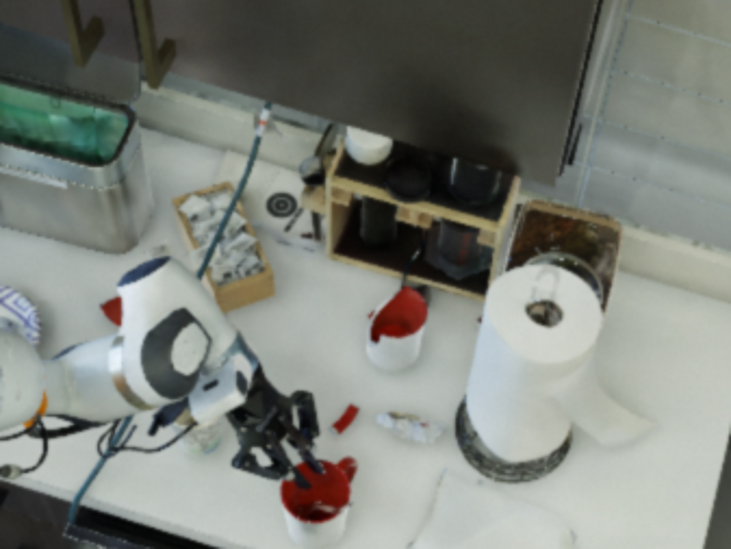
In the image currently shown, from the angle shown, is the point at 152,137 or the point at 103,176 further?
the point at 152,137

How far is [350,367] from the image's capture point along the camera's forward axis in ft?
6.867

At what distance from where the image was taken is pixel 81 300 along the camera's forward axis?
7.037 feet

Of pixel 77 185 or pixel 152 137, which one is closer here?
pixel 77 185

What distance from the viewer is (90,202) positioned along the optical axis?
2083mm

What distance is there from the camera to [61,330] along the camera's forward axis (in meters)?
2.117

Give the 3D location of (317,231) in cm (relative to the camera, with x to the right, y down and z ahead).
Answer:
(-7.0, -6.4, 217.9)

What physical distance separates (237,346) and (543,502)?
521mm

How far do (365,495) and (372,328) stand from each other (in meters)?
0.248

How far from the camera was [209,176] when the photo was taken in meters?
2.269

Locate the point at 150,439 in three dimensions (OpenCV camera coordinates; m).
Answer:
(-0.294, 0.228, 2.027)

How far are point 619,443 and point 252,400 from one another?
563 millimetres

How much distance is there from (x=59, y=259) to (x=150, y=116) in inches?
10.66

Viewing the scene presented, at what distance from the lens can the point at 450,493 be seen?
6.482ft

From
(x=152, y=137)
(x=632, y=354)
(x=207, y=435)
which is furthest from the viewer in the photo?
(x=152, y=137)

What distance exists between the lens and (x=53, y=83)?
2.077 metres

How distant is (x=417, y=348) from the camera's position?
2.068 meters

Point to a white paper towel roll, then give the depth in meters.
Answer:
(510, 369), 1.781 meters
